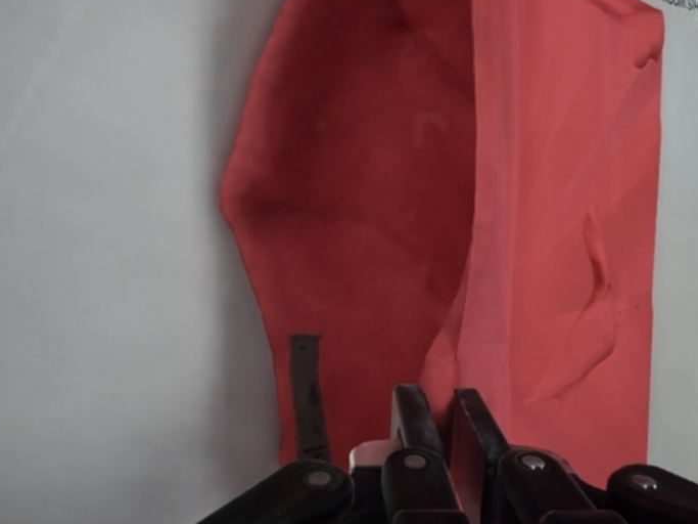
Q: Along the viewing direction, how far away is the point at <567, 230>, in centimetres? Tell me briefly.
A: The depth is 31.7 cm.
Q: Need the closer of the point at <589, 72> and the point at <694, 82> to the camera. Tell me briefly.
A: The point at <589, 72>, by the look of it.
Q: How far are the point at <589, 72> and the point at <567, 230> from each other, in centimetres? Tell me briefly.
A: Looks like 7.8 cm.
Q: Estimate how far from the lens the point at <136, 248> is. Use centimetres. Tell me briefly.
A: Around 20.5 cm.
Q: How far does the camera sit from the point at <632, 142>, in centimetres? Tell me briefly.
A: The point at <632, 142> sits about 34.6 cm away.
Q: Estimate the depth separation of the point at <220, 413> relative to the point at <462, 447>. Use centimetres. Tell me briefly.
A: About 8.2 cm.
